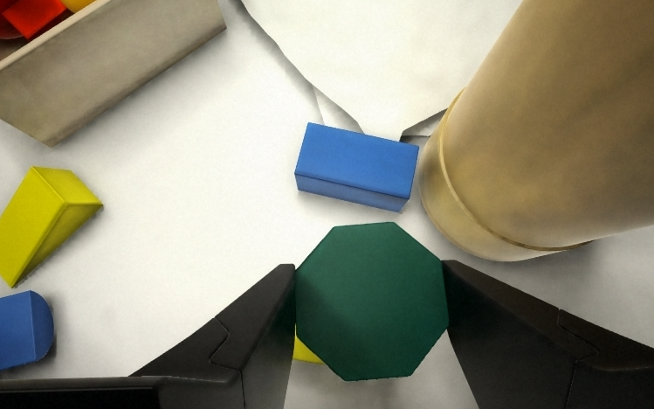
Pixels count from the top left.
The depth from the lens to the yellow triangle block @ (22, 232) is 22 cm.
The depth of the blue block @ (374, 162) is 21 cm.
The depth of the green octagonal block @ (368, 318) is 10 cm.
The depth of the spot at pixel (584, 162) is 11 cm.
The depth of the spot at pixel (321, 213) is 24 cm.
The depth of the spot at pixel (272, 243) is 23 cm.
